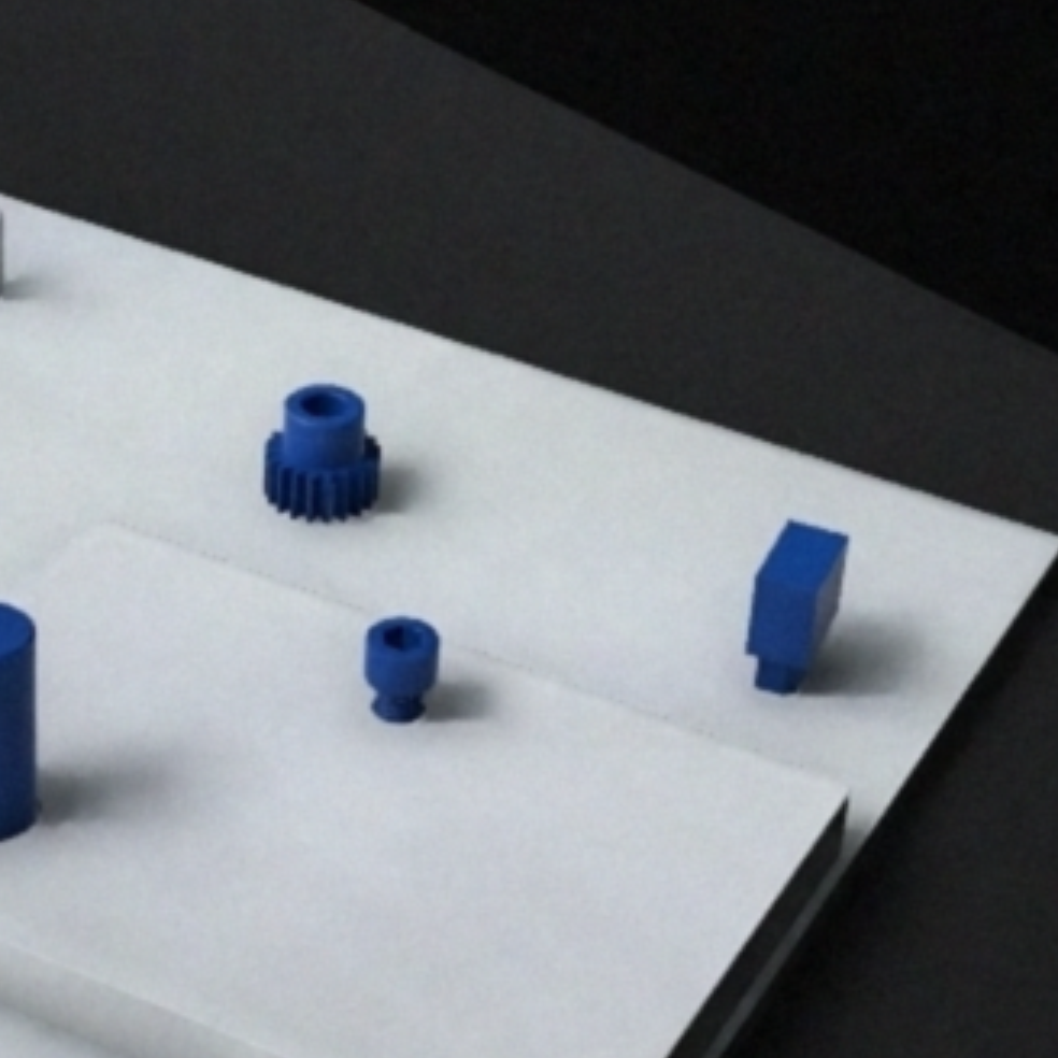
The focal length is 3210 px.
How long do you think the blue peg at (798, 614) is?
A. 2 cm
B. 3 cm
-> B.
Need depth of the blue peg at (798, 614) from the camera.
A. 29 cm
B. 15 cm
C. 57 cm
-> C.
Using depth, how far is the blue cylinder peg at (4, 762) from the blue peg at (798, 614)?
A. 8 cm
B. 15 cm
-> B.
